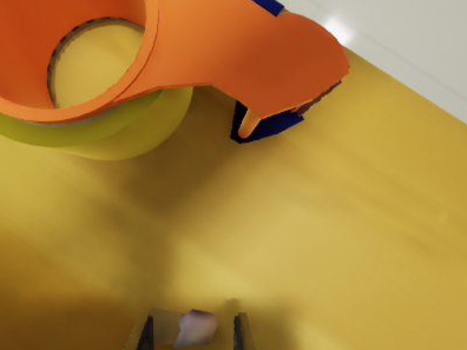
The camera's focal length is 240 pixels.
Input: What vertical jog, in the gripper frame, puts the fingertips in line with the point at (x=31, y=10)?
Output: 0.161 metres up
Input: sideways + vertical offset from gripper axis to the point at (x=65, y=41)
Output: 0.078 metres left; 0.157 metres up
Input: What lateral offset separates the small pinkish scrap from the gripper's fingertips?
Output: 0.002 metres left
Input: Along the gripper's pointing direction, would the point at (x=65, y=41) lie beyond a 0.093 metres advance? Return a boolean.
Output: false
Input: To grab the point at (x=31, y=10), do I steer left or right?
Output: left
Input: From the fingertips, how far forward (along the gripper axis) is the small pinkish scrap?
Output: 0.006 metres
